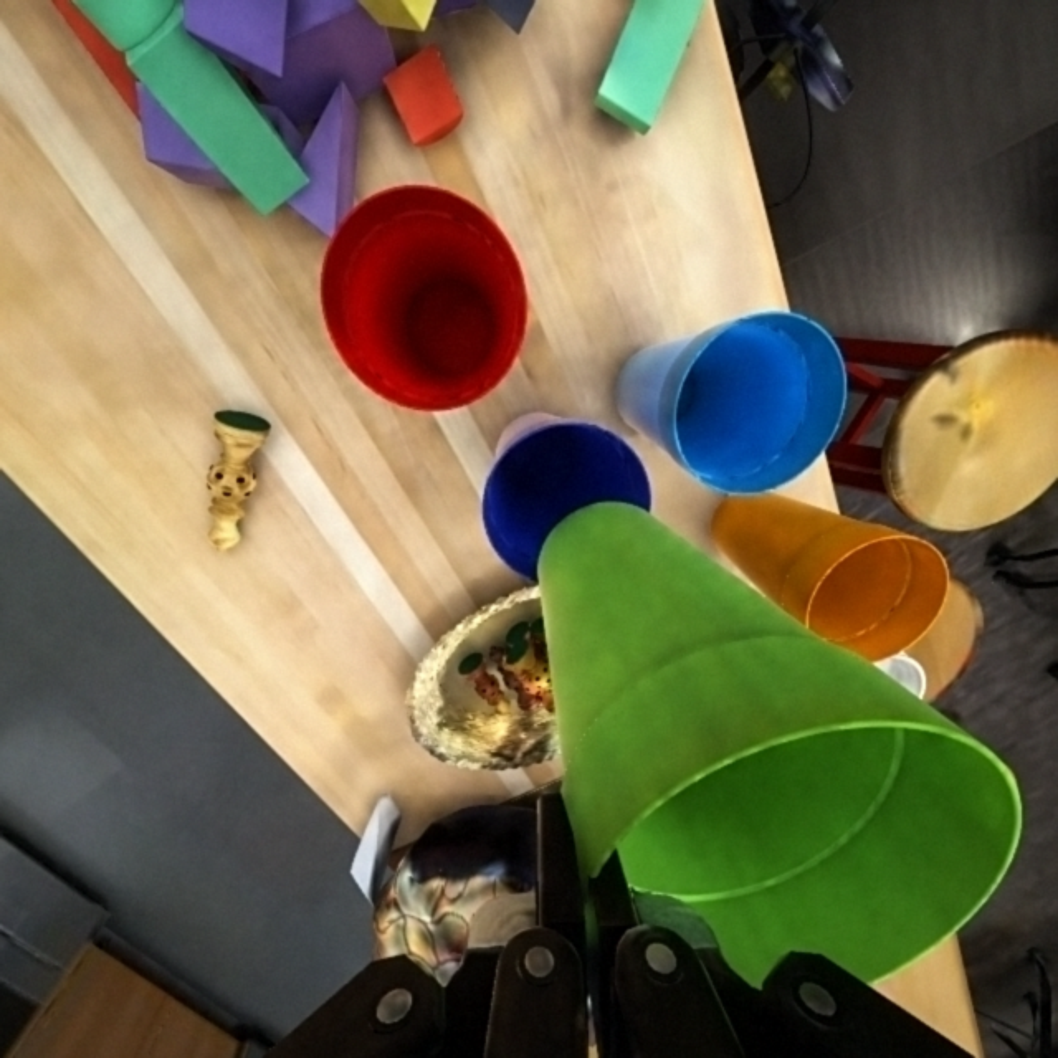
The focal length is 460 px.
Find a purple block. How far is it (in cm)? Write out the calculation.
Pixel: (336, 129)
Edges: (312, 224), (352, 99)
Apparent span = sqrt((352 - 312)^2 + (224 - 99)^2) = 131 px
Physical span: about 7.6 cm
Depth = focal length * physical span / apparent span = 460 * 7.6 / 131 = 26.7 cm
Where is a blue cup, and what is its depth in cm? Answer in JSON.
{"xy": [751, 440], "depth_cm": 28.6}
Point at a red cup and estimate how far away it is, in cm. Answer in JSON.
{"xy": [414, 253], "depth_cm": 25.6}
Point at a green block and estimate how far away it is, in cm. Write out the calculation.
Pixel: (625, 93)
Edges: (616, 43), (675, 68)
Apparent span = sqrt((675 - 616)^2 + (68 - 43)^2) = 64 px
Physical span: about 3.7 cm
Depth = focal length * physical span / apparent span = 460 * 3.7 / 64 = 26.6 cm
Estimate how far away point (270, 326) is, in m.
0.33
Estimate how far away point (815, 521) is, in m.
0.30
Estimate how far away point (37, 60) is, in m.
0.27
